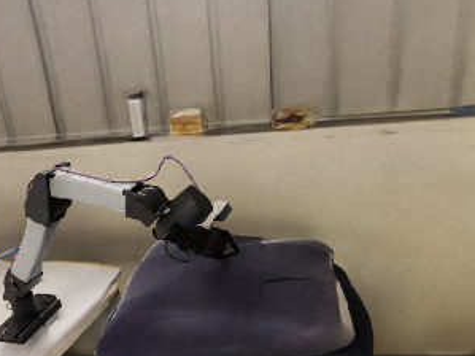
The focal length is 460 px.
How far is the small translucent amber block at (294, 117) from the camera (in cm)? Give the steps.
Physical size: about 13.7 cm
Opposite edges: (271, 117), (308, 117)
Size in the image = 308 - 271 = 37 px
Distance from the camera = focal length * physical size / size in the image = 460 * 13.7 / 37 = 170.3 cm
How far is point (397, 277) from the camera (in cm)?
198.1
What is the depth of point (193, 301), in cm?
100.2
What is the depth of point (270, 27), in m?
1.69
